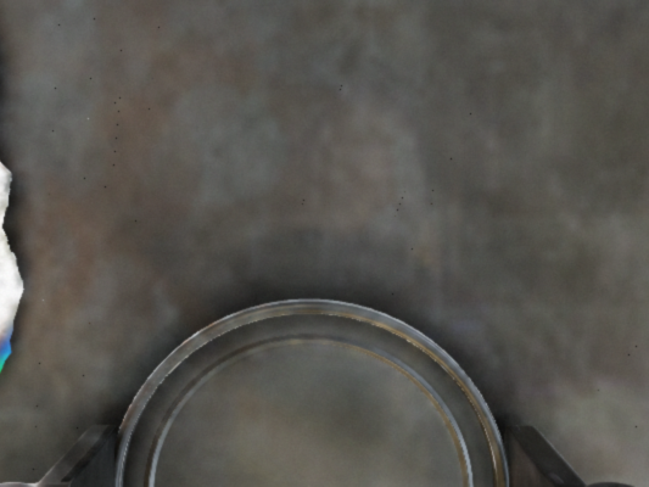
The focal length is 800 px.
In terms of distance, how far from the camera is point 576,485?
0.13m

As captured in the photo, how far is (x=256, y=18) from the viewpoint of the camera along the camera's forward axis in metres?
0.16

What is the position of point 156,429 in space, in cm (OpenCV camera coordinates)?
(-3.4, 3.8, 16.2)

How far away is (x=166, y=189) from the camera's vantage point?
0.532 ft

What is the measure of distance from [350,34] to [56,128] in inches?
2.44

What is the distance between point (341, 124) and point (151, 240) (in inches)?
1.78

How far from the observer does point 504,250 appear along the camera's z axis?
0.17 metres

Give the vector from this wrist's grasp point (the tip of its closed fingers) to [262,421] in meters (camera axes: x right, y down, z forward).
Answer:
(-0.009, -0.011, -0.013)

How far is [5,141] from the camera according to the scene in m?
0.16

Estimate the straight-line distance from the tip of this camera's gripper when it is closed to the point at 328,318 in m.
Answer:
0.04

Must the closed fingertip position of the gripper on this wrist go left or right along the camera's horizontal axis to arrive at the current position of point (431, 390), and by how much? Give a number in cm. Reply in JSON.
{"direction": "right", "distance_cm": 2.5}

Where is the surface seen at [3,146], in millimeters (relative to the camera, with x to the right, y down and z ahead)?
(-65, -20, 161)

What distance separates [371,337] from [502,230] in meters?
0.04

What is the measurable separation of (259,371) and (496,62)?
3.09 inches

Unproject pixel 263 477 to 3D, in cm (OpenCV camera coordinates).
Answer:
(-1.2, 4.8, 16.4)

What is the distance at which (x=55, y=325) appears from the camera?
16.4 cm

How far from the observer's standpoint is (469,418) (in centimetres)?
16.4

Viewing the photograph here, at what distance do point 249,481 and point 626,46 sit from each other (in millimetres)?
117

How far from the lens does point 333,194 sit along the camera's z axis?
6.43 inches

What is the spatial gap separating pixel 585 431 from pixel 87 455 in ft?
0.33

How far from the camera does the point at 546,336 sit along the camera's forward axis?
16.7 centimetres
